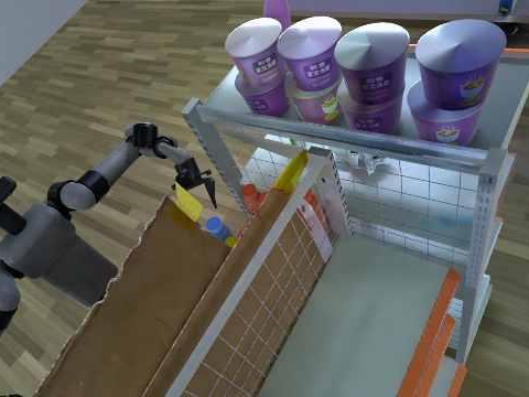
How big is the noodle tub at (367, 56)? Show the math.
Actual size: about 15.8 cm
Opposite edges: (363, 25), (392, 99)
Size in pixels = sqrt((392 - 363)^2 + (99 - 25)^2) = 79 px
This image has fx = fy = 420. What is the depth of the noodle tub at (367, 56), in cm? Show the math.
Distance = focal length * actual size / size in pixels = 420 * 15.8 / 79 = 84.0 cm
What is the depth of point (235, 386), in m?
1.025
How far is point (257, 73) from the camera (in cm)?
98.1
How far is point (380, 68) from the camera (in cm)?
77.2
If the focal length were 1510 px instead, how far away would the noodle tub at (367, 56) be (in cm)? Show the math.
Distance = focal length * actual size / size in pixels = 1510 * 15.8 / 79 = 302.0 cm
